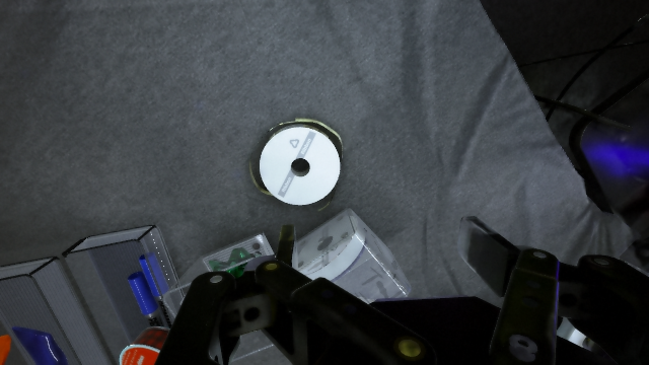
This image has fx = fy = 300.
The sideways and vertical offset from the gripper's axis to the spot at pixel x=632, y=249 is 37.7 centimetres to the right and 12.0 centimetres down.
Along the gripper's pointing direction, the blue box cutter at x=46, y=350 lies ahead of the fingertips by 10.1 centimetres.
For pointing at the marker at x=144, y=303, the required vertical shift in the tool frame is down.
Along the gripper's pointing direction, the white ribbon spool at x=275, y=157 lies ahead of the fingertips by 14.5 centimetres.
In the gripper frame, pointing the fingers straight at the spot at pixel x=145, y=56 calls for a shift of 19.0 centimetres to the left and 10.7 centimetres up.
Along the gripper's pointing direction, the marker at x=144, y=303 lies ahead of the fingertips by 13.4 centimetres.
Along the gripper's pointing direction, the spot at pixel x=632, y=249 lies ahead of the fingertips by 17.6 centimetres.
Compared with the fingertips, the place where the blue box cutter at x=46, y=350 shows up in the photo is lower.
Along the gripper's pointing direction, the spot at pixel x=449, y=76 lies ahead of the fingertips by 17.4 centimetres.
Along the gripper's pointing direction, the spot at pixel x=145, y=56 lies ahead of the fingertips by 15.5 centimetres.
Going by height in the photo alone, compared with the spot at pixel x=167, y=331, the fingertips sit higher.
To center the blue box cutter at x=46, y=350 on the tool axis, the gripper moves 30.6 centimetres to the left and 17.7 centimetres down.
